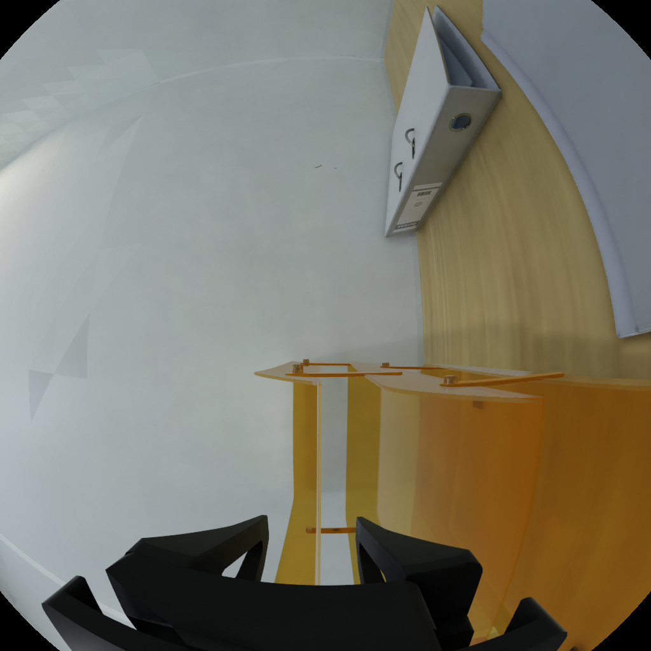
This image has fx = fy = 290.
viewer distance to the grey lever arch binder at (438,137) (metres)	0.259
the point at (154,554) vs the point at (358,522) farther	point at (358,522)
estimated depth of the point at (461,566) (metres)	0.045
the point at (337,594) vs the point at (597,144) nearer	point at (337,594)
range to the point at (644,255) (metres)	0.082
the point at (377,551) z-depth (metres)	0.070
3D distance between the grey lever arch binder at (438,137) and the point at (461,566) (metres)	0.355
